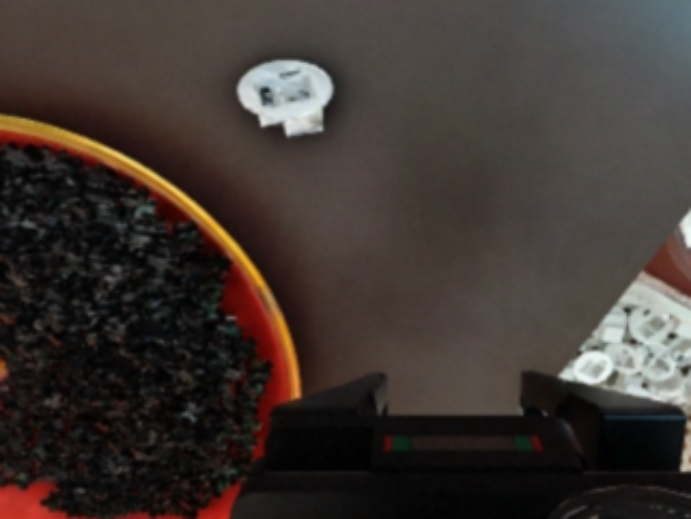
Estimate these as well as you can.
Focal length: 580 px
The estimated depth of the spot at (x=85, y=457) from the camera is 30.9 centimetres.
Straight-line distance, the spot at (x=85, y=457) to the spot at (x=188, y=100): 19.0 centimetres.
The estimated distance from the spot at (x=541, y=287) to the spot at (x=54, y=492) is 27.1 centimetres.
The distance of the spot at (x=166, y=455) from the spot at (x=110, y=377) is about 4.7 centimetres.
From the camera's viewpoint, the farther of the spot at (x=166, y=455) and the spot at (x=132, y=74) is the spot at (x=166, y=455).
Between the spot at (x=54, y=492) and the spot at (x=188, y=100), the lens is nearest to the spot at (x=188, y=100).
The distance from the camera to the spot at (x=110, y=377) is 26.7 centimetres.
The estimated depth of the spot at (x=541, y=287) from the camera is 24.9 centimetres.
